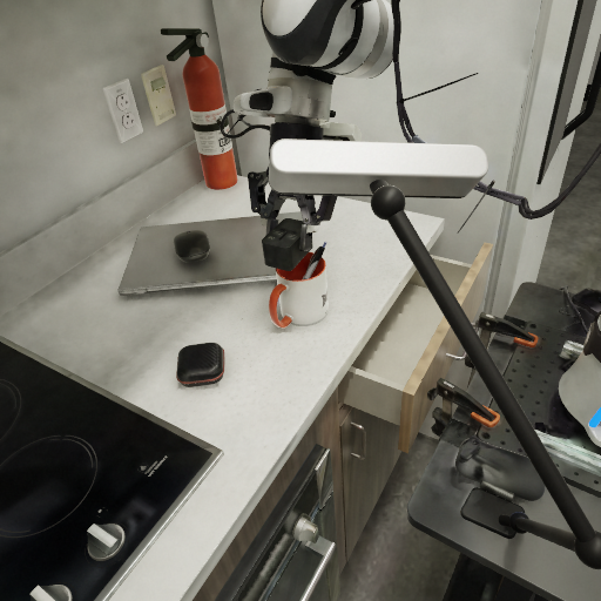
Would the spot at pixel <427, 544> be farther from the viewpoint than the black rounded block at <194, 241>?
Answer: Yes.
The spot at pixel <432, 18>: less than 200 centimeters from camera?
Answer: Yes.
In this picture, how far from the camera is the red fire extinguisher at <204, 128>?
Answer: 116.1 centimeters.
Distance, the black rounded block at <194, 241> to the red fire extinguisher at <204, 128>?
Answer: 32.9 centimeters.
What depth would a depth sensor at the camera report for the black case at <193, 369>?
Answer: 74.9 centimeters.
What's the z-distance of the spot at pixel <107, 358> from the camera?
Answer: 82.8 centimeters.
What's the extra depth of the spot at pixel <552, 268> beyond the spot at pixel <238, 183>?
Answer: 103.3 centimeters.
